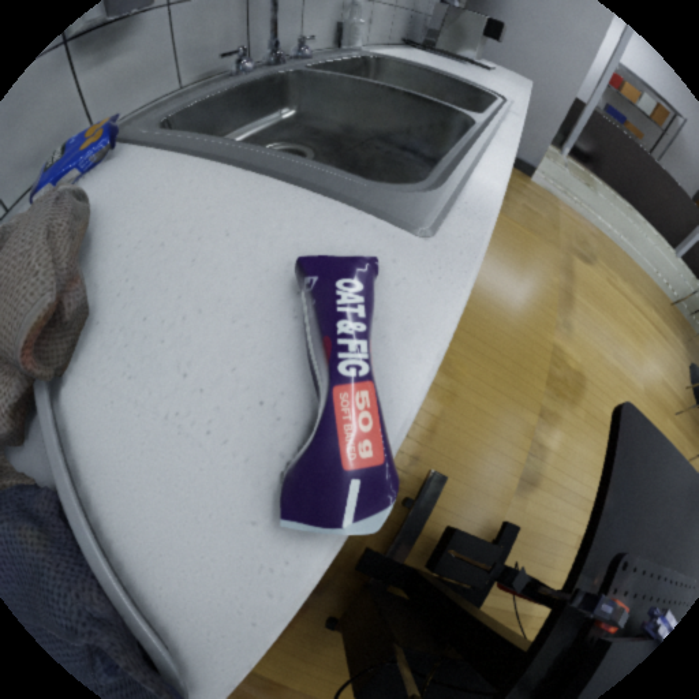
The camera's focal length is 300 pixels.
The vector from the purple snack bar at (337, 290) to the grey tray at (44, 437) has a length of 19 cm.
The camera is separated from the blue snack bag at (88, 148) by 20 cm.
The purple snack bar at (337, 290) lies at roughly 15 cm from the camera.
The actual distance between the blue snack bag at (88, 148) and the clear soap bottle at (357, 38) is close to 87 cm.
